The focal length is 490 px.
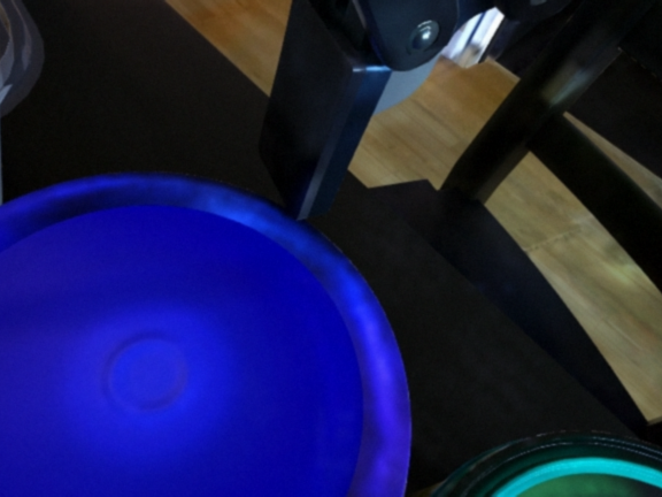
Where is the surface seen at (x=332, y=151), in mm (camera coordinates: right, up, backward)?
(0, 17, -84)

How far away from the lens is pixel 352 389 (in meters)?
0.086

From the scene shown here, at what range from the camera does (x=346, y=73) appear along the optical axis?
2.83 inches

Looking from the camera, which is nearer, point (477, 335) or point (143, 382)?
point (143, 382)

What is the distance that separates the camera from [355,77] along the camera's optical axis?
0.235 ft

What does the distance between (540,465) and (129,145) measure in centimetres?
16.9

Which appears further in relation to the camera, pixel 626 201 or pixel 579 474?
pixel 626 201

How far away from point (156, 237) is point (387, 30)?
5.6cm

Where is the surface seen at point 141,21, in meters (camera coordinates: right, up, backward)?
(-0.092, 0.110, -0.229)

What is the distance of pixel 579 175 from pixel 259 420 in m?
0.551

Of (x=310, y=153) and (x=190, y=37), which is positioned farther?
(x=190, y=37)

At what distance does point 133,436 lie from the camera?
0.233 feet

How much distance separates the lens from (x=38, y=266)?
82 millimetres

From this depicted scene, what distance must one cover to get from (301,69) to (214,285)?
4.1 cm

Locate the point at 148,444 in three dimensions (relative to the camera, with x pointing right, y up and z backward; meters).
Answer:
(-0.027, -0.029, -0.071)

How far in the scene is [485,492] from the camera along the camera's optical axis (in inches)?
3.18

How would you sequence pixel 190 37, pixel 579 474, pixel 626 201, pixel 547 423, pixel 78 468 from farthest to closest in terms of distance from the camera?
pixel 626 201, pixel 190 37, pixel 547 423, pixel 579 474, pixel 78 468

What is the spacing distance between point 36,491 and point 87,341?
22mm

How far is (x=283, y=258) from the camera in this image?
0.097 m

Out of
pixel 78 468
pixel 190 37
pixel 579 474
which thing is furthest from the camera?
pixel 190 37

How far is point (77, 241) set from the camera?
87 mm

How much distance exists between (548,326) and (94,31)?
52.3 centimetres

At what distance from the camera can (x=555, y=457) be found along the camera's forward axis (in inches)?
3.46
